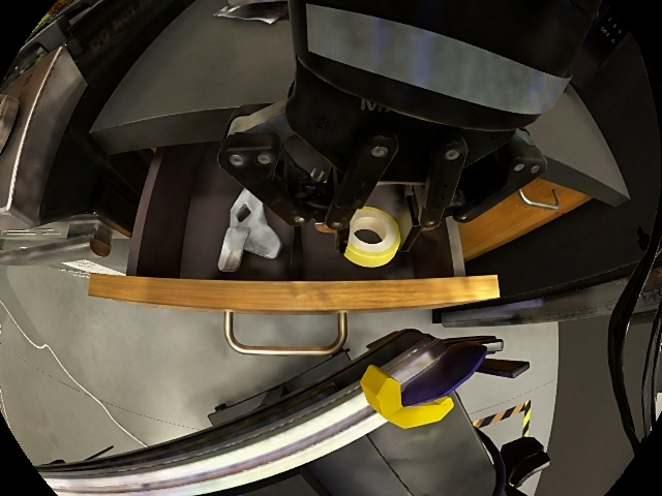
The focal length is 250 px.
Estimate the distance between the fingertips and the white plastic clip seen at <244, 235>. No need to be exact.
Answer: approx. 14 cm
